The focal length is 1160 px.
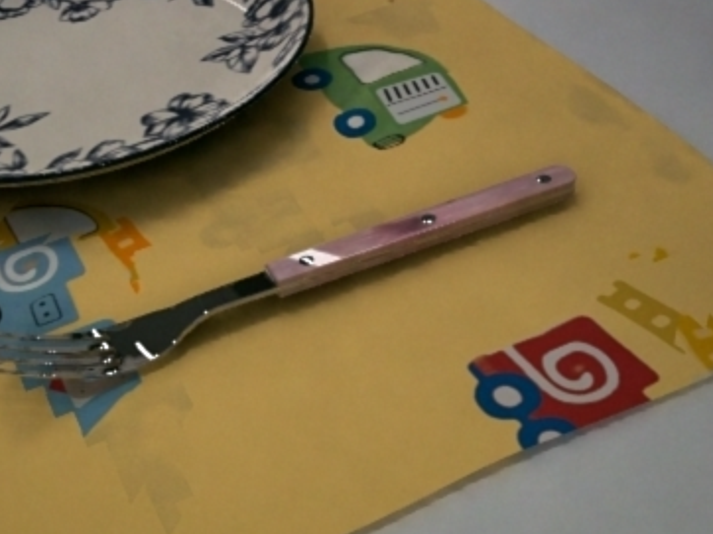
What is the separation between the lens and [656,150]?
433 millimetres

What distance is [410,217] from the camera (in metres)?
0.399

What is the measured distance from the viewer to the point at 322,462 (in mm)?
328

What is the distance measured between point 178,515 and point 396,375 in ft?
0.264

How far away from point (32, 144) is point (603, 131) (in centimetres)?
22.4

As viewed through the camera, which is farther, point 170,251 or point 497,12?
point 497,12

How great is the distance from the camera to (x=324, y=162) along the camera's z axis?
17.59 inches

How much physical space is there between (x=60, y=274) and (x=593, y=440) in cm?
19.5

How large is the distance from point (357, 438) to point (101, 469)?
76 mm

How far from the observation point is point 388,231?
39.3 centimetres

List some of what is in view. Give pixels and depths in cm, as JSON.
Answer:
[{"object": "pink handled utensil", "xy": [296, 270], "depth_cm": 37.9}]

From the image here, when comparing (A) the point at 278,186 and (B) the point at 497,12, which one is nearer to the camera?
(A) the point at 278,186

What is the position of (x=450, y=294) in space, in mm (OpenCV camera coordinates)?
(30, 9, 380)

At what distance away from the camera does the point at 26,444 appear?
13.48 inches

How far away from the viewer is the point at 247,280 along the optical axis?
1.250ft

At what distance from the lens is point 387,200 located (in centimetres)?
42.4

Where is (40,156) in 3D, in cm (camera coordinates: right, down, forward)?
(-12.5, -4.4, 45.5)

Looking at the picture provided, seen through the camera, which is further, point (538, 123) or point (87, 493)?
point (538, 123)
